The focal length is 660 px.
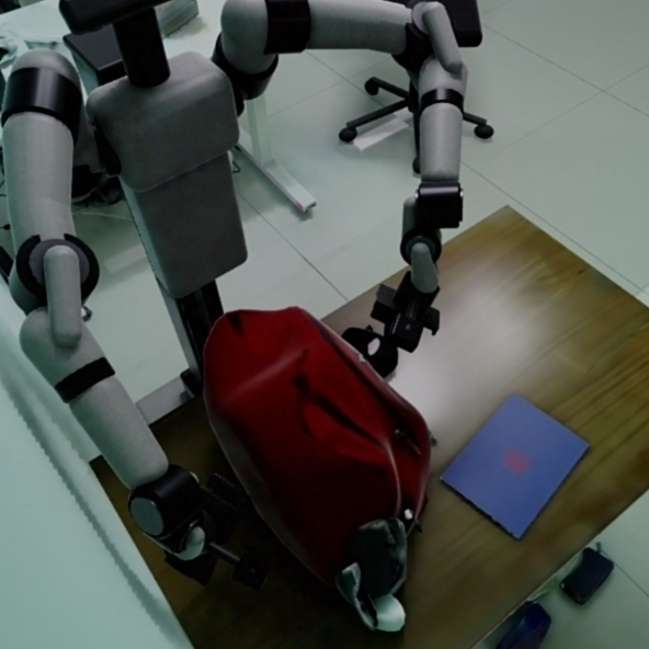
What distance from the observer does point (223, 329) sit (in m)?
1.005

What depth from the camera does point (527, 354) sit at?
120.2 cm

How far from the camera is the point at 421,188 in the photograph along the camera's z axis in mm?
893

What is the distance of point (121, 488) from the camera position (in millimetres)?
1076

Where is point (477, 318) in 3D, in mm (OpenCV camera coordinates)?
(292, -11, 1256)

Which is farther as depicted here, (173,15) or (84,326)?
(173,15)

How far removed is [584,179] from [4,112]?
2.281m

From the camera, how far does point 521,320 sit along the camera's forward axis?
1.249 metres

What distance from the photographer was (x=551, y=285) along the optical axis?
1.298 m

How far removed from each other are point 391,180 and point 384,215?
200mm

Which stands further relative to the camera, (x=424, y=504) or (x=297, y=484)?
(x=424, y=504)

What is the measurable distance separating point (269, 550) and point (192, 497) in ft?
1.086

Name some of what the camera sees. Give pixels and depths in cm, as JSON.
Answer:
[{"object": "blue notebook", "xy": [489, 479], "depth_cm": 105.0}, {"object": "red backpack", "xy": [305, 411], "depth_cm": 83.4}]

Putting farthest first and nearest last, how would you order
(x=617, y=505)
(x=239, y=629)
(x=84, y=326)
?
(x=617, y=505), (x=239, y=629), (x=84, y=326)

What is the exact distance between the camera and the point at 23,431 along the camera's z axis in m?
0.662

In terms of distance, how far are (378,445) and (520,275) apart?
1.992 feet

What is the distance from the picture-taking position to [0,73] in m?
1.629

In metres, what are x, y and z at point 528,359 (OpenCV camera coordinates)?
(0.372, 0.063, 1.196)
